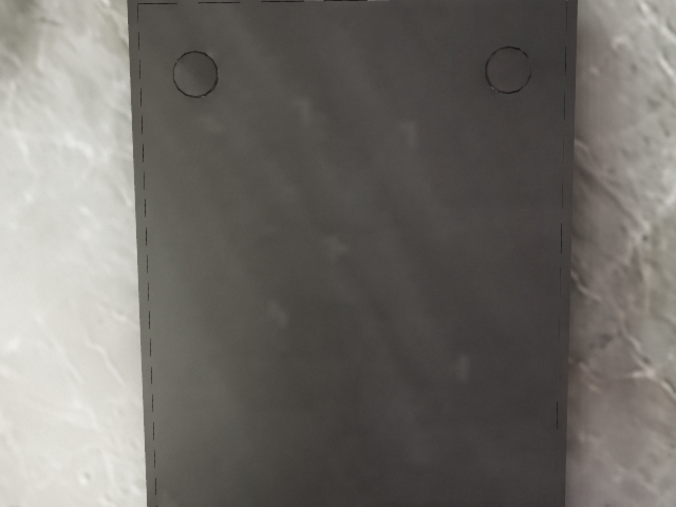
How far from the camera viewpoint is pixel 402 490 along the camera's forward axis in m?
0.113

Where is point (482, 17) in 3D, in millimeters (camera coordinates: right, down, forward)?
(21, -35, 105)

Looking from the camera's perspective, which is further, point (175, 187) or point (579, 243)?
point (579, 243)

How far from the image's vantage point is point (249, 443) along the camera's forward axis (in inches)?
4.46

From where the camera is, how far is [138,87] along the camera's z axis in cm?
10.8

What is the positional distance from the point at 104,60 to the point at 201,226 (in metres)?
0.045

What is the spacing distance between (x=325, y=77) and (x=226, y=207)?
0.025m

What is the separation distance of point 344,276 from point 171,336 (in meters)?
0.029

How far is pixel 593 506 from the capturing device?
140mm

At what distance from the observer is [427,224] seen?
0.109 m

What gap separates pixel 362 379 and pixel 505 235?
31 mm

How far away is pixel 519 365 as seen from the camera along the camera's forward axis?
11.1cm

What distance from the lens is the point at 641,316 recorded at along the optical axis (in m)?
0.135

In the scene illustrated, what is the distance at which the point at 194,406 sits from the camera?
0.370ft

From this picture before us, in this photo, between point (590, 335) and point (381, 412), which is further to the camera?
point (590, 335)

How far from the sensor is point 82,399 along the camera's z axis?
5.52 inches

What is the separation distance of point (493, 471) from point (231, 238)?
5.5 centimetres

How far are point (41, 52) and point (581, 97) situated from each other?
100 mm

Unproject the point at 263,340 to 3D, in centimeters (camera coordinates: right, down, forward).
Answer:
(-1.2, 1.4, 11.1)

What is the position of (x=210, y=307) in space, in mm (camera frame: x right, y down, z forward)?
(-20, 8, 111)

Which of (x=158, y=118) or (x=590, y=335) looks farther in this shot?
(x=590, y=335)
